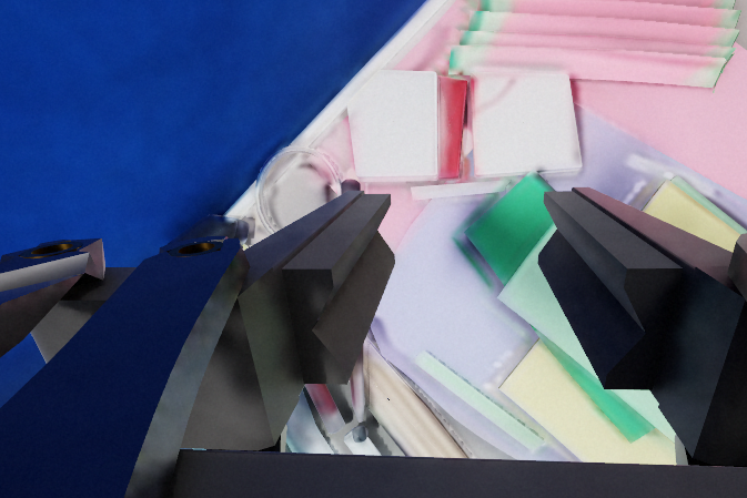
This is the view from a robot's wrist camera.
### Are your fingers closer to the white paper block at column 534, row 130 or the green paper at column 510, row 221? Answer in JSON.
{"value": "green paper"}

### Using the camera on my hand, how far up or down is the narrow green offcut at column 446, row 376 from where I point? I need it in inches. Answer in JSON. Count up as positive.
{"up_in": -4.1}

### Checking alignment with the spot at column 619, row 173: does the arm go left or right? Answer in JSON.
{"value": "right"}

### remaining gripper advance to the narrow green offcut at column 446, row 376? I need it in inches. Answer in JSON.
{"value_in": 2.6}

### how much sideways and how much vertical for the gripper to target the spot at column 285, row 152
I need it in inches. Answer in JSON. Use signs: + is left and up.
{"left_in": 4.1, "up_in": 0.3}

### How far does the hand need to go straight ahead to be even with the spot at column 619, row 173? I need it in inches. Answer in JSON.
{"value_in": 4.6}

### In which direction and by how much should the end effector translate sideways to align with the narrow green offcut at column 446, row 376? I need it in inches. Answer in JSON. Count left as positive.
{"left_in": 0.2}

